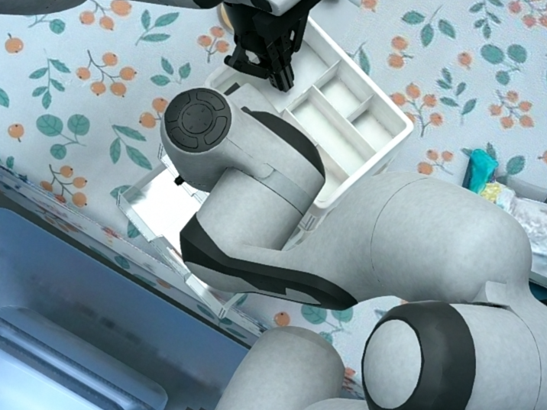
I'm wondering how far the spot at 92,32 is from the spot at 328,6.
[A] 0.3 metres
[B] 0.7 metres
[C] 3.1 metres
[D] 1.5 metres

A

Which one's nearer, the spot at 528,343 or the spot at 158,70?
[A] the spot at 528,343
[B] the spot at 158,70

A

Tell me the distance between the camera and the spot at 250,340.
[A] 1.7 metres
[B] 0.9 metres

A

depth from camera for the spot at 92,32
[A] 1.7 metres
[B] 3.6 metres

A

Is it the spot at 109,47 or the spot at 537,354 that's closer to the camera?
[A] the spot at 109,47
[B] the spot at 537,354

B

